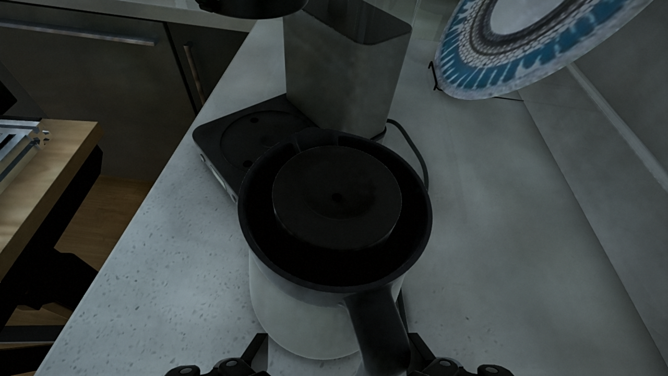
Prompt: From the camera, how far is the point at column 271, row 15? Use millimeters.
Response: 240mm

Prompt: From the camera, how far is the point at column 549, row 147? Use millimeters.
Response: 522mm

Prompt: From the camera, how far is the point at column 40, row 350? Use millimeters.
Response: 533mm

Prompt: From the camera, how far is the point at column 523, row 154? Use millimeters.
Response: 508mm

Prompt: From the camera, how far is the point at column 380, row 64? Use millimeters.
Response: 332mm

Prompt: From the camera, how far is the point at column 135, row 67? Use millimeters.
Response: 906mm

